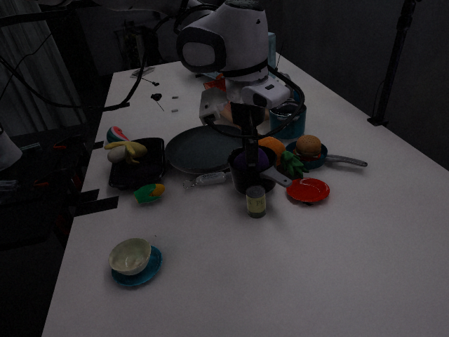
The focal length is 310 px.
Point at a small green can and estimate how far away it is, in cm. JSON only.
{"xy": [257, 196], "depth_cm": 66.3}
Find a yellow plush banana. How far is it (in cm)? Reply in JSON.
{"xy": [130, 152], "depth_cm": 87.0}
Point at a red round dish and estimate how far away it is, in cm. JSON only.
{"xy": [314, 188], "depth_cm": 75.4}
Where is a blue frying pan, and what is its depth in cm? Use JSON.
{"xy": [320, 161], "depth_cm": 81.0}
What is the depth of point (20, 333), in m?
1.363
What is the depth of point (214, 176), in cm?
81.3
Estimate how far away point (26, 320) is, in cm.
141.3
